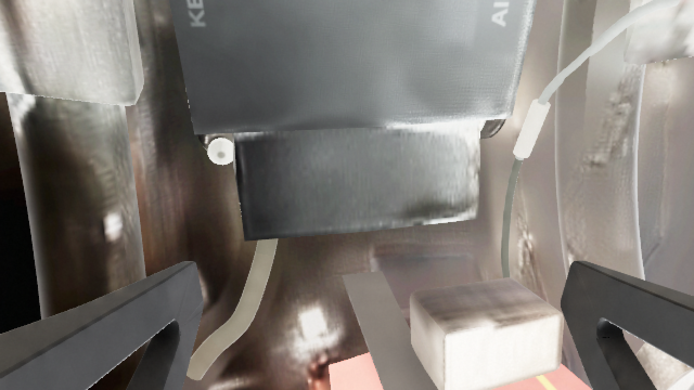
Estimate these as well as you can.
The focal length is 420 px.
Can you tell me the distance from the gripper's fingers to the surface at (x=545, y=231)? Answer: ~142mm
Under 99mm from my fingertips to the surface at (x=549, y=148)? Answer yes or no. Answer: no
need to line up on the surface at (x=530, y=320), how much each way Answer: 56mm right, 39mm down
